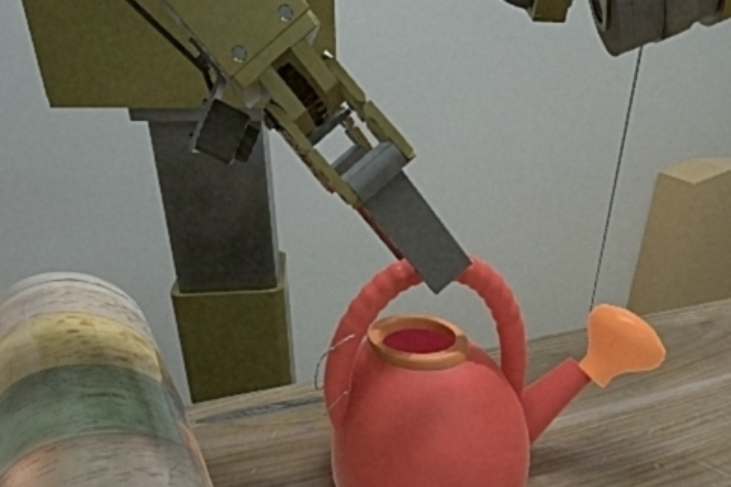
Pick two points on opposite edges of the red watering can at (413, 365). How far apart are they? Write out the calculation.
Real span ≈ 14.4 cm
Edge pixels: (351, 302), (526, 479)
Span in the image = sqrt((526 - 351)^2 + (479 - 302)^2) = 249 px
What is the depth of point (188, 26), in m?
0.21
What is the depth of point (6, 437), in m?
0.26
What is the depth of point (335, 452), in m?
0.34
